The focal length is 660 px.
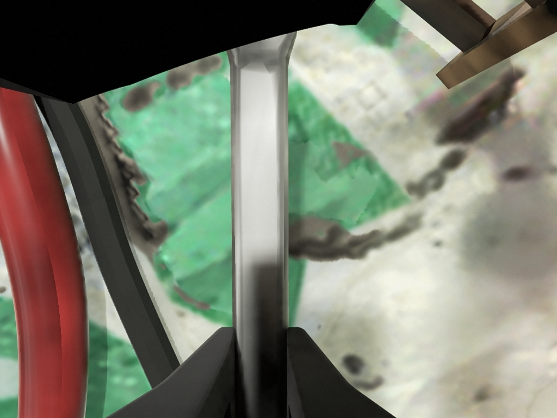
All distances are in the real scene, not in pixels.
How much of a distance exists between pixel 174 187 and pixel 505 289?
0.09m

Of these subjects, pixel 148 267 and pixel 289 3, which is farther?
pixel 148 267

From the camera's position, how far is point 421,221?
177 mm

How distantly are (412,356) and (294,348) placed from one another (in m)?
0.08

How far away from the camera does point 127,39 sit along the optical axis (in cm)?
1.8

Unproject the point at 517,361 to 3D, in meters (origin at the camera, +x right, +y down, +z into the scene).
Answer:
(0.065, 0.041, 0.179)

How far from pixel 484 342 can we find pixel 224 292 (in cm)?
7.2

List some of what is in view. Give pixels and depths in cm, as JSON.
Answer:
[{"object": "black cable", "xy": [58, 113], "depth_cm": 16.7}]

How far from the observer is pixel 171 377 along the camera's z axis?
9.3 cm

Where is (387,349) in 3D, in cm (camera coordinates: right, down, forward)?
(3.0, 3.8, 17.9)

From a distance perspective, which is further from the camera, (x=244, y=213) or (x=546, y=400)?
(x=546, y=400)

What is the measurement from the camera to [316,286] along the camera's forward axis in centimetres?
17.9

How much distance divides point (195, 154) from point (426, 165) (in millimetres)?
62

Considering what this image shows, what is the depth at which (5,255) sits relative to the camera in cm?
15.7

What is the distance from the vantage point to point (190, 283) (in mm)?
179

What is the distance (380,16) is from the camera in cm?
17.3

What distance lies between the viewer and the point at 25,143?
154mm

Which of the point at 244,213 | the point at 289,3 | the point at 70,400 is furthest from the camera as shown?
the point at 70,400
